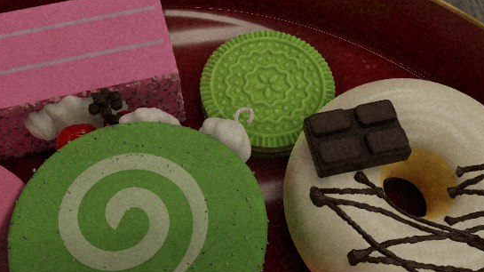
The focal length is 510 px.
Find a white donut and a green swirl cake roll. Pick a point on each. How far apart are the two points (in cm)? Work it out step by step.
White donut: at (383, 256), depth: about 12.2 cm
Green swirl cake roll: at (138, 236), depth: about 11.8 cm
Offset across the image: about 5.7 cm
Depth offset = 12.2 - 11.8 = 0.4 cm
Straight-line distance = sqrt(offset across the image^2 + depth offset^2) = sqrt(5.7^2 + 0.4^2) = 5.7 cm
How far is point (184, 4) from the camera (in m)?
0.189
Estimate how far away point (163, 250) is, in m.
0.117
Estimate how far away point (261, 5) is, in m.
0.188
